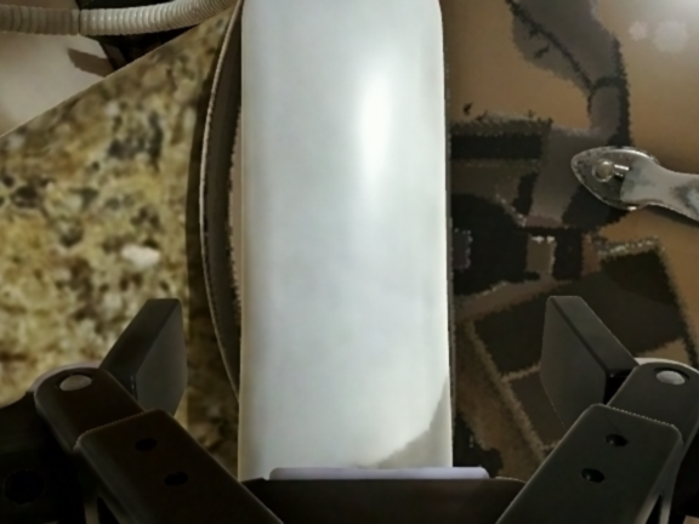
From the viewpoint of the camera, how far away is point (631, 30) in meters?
0.19

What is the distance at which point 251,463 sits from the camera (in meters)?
0.17

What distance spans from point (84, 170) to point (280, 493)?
0.16m

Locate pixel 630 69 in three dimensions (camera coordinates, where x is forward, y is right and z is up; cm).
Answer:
(19.1, 7.6, 5.2)

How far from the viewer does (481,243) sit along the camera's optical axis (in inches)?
7.95

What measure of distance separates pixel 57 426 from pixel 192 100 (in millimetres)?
134

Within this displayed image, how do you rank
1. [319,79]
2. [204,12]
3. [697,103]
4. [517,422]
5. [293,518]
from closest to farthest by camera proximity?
1. [293,518]
2. [319,79]
3. [697,103]
4. [517,422]
5. [204,12]

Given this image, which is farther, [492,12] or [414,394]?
[492,12]

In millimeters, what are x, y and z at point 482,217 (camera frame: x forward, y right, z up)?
(201, 38, 13)

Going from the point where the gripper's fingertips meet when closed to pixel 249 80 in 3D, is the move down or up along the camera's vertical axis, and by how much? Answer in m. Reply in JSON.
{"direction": "up", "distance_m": 0.056}

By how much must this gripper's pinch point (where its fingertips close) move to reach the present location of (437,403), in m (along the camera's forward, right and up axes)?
(0.005, 0.019, -0.022)

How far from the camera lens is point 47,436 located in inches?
4.20

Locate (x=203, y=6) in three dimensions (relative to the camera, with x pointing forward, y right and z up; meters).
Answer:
(0.351, -0.073, 0.127)

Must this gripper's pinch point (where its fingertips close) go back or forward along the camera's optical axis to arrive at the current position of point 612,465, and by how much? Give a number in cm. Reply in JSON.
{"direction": "back", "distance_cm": 8.5}

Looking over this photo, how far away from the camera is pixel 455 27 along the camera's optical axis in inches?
7.68

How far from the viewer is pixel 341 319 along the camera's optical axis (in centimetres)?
16.1

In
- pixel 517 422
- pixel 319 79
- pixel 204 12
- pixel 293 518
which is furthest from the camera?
pixel 204 12

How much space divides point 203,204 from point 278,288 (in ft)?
0.17

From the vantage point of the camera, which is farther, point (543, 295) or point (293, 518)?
point (543, 295)

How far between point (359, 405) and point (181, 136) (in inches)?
4.05

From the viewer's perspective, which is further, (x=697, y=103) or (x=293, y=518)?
(x=697, y=103)

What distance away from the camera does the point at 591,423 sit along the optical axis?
0.298 ft

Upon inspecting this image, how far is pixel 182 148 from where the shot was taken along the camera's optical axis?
21.5 centimetres

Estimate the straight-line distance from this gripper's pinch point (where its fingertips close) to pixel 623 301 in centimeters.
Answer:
8.2

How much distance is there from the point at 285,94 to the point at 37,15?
0.28 m

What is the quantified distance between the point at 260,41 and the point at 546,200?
0.293 feet

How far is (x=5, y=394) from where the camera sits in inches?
9.04
